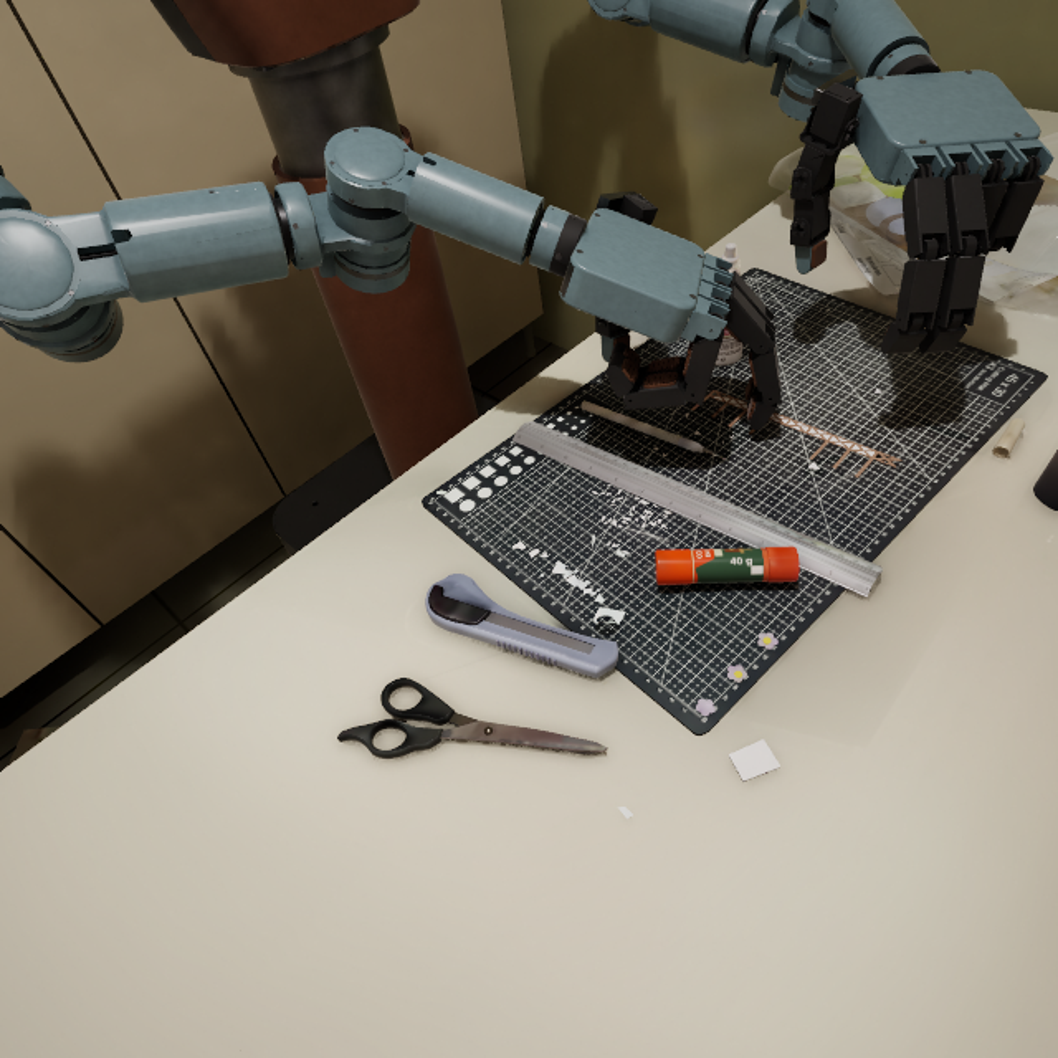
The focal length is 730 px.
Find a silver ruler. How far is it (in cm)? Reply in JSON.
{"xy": [759, 533], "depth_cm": 53.4}
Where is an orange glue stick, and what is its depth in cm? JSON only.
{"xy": [739, 561], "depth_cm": 49.6}
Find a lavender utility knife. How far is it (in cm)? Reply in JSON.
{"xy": [478, 610], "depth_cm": 51.4}
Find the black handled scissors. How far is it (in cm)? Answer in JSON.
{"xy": [430, 736], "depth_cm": 46.3}
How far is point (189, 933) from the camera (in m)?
0.412
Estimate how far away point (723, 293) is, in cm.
51.5
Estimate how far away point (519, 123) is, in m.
1.577
